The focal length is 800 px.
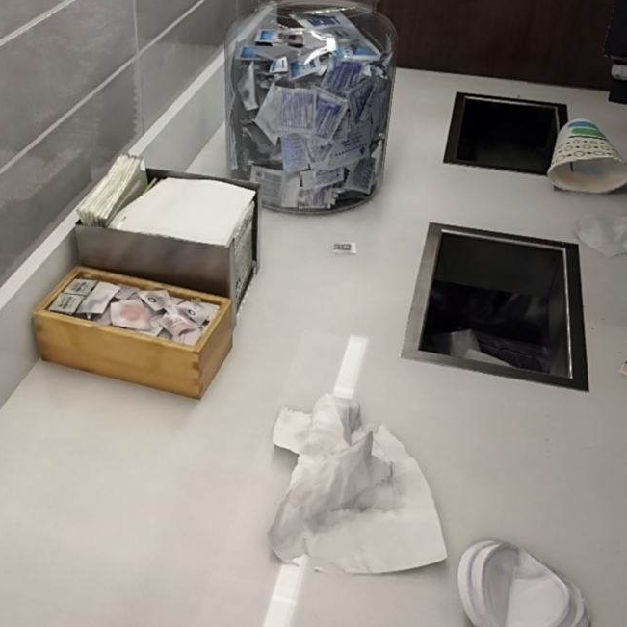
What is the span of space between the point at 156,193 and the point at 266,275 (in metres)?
0.16

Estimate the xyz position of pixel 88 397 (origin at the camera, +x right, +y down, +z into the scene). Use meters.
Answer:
(-0.220, 0.082, 0.761)

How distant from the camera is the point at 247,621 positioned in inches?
22.85

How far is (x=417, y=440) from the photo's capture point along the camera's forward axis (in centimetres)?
74.2

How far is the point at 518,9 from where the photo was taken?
4.661ft

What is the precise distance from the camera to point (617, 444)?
2.474 feet

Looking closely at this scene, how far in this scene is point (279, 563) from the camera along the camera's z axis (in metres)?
0.62

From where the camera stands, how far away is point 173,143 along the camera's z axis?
108.5 centimetres

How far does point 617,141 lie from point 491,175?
0.848 ft

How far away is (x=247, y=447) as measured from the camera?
721 mm

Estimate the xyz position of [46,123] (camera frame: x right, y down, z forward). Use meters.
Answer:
(-0.260, -0.184, 0.764)

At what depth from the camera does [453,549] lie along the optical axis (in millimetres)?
646
